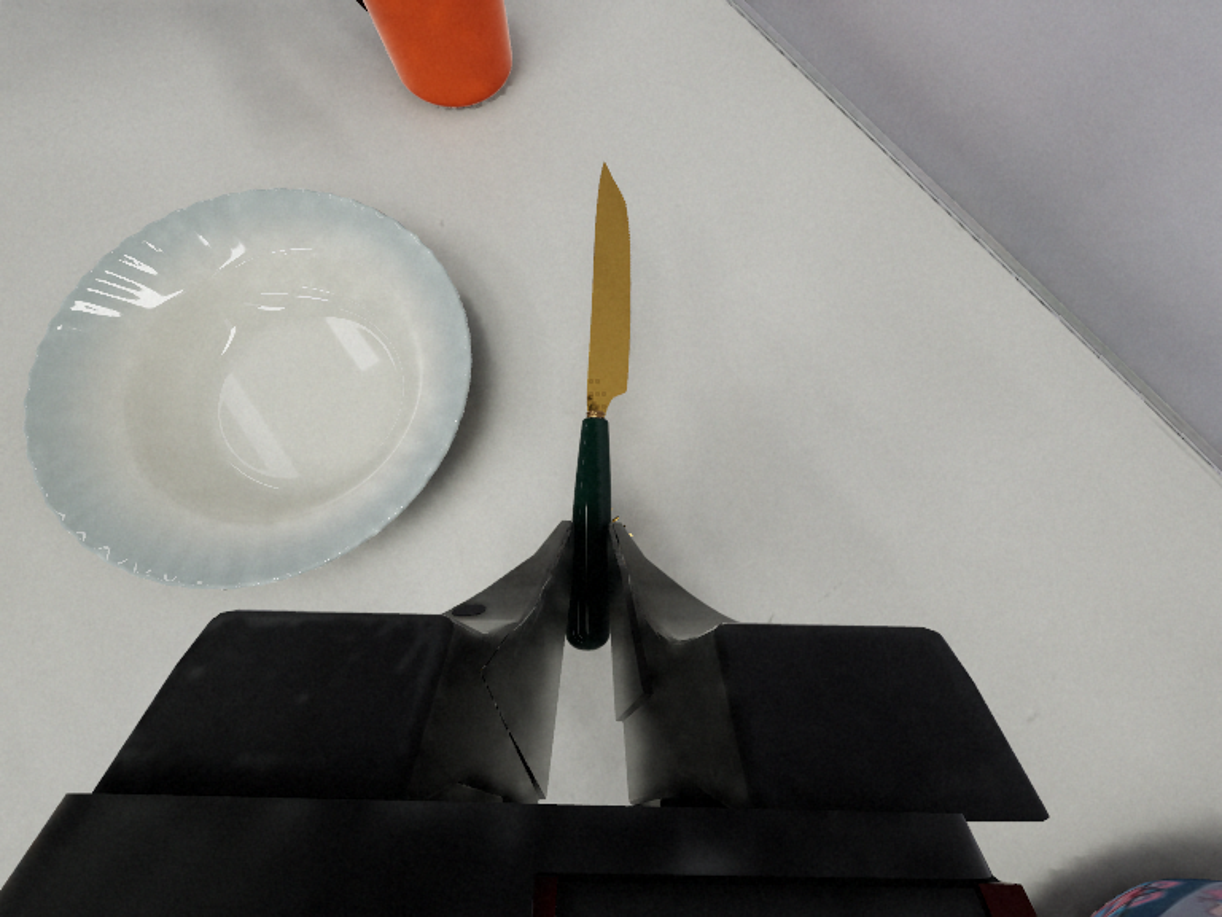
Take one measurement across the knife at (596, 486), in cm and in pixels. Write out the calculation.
Actual size ≈ 19.2 cm
Edge pixels: (585, 651), (617, 188)
Size in pixels = sqrt((617 - 585)^2 + (651 - 188)^2) = 464 px
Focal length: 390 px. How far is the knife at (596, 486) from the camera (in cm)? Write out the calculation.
Distance from the camera = focal length * actual size / size in pixels = 390 * 19.2 / 464 = 16.1 cm
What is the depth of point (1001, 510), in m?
0.237
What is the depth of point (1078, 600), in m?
0.228
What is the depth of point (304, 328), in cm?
23.7
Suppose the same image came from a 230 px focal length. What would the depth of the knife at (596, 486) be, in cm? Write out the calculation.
Distance from the camera = focal length * actual size / size in pixels = 230 * 19.2 / 464 = 9.5 cm
